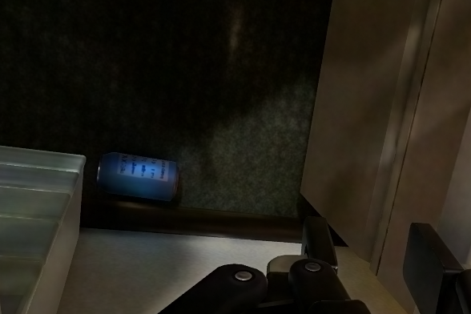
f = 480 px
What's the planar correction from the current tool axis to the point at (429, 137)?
Move the gripper 11.1 centimetres to the right and 2.7 centimetres down.
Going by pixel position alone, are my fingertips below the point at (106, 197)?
Yes.
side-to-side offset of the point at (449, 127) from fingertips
12.0 centimetres to the right, roughly.
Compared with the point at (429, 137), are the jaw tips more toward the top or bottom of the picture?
The jaw tips are closer to the bottom edge than the point at (429, 137).
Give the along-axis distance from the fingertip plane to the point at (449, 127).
About 26.7 centimetres, forward only.
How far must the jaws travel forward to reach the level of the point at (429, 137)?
Around 29.3 centimetres forward.
